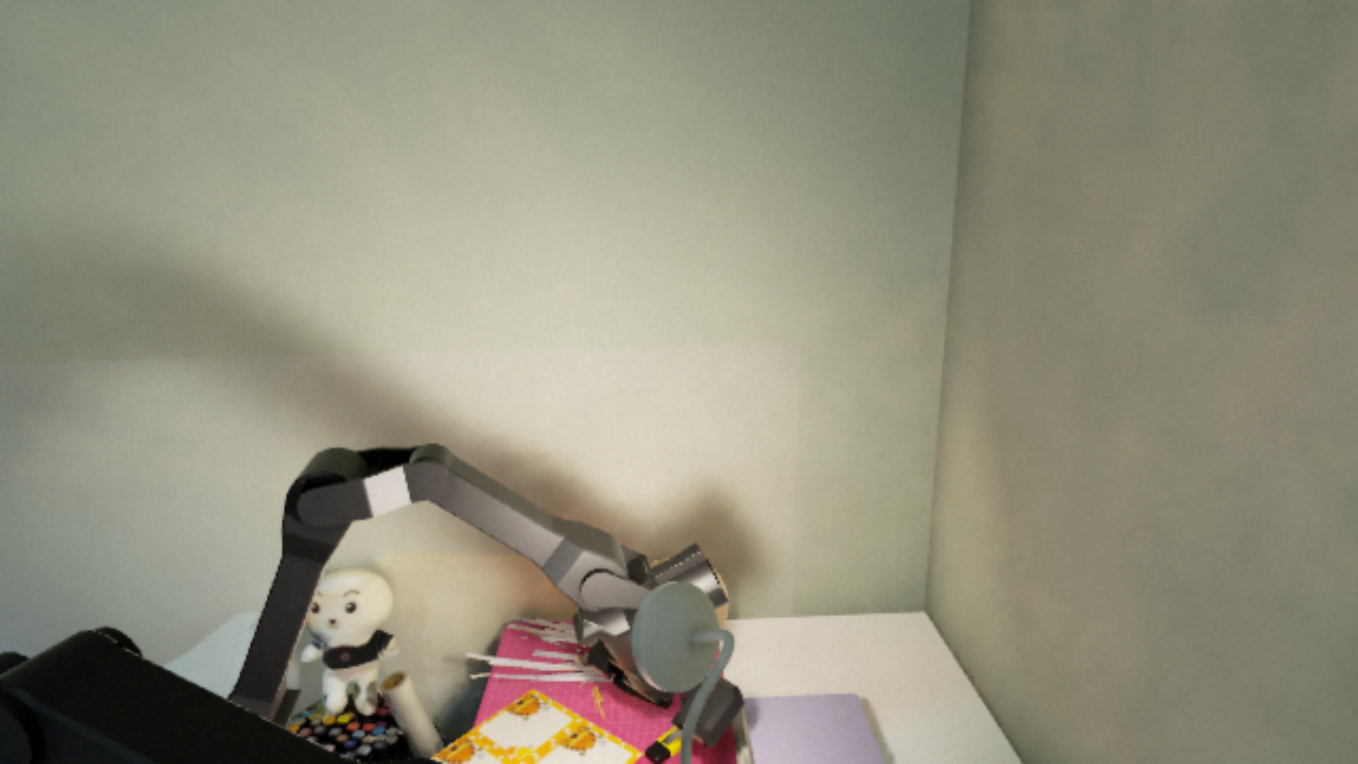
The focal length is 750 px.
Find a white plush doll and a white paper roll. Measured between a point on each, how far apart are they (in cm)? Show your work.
White plush doll: pixel (357, 650), depth ~ 103.2 cm
White paper roll: pixel (397, 686), depth ~ 97.6 cm
Difference across the image ~ 8.1 cm
Depth difference = 103.2 - 97.6 = 5.6 cm
Distance = sqrt(difference across the image**2 + depth difference**2) = sqrt(8.1**2 + 5.6**2) = 9.8 cm
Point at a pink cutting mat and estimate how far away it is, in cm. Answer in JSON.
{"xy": [637, 720], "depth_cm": 89.2}
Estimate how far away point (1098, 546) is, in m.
0.69
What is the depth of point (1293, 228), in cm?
46.9
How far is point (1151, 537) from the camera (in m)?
0.61
